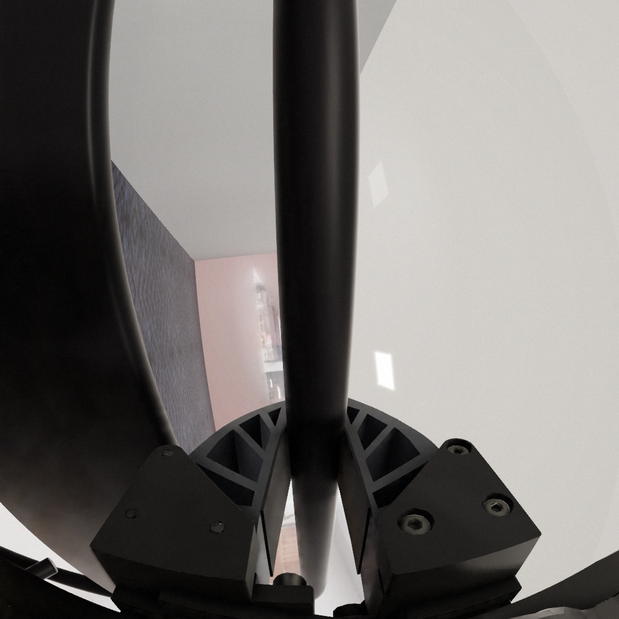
Could you tell me how far apart point [277, 525] and point [68, 389] really are? I need it in cm. Leave out the unit. 6.5
Checking: how far is point [526, 555] from my camera right now? I need it in cm. Leave out the unit. 3.2
Point [296, 297] is how far from the camera? I need it in cm. Leave out the unit. 6.3
How far into the scene is point [277, 525], counting from the camera? I need it in cm. Leave out the unit. 6.9
At what distance from the camera does point [297, 386] appear? I need it in cm. Leave out the unit. 7.3
Distance between point [296, 297] and point [137, 387] please
I need it in cm. Leave out the unit. 4.5
